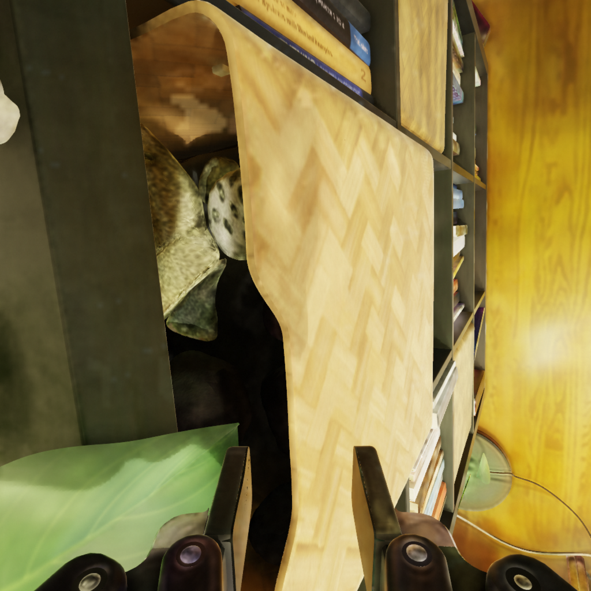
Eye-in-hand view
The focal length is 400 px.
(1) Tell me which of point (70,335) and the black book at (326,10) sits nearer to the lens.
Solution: point (70,335)
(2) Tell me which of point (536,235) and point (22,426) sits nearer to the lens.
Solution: point (22,426)
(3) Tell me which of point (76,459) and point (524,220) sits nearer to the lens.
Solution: point (76,459)
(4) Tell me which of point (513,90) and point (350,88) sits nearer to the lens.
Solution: point (350,88)
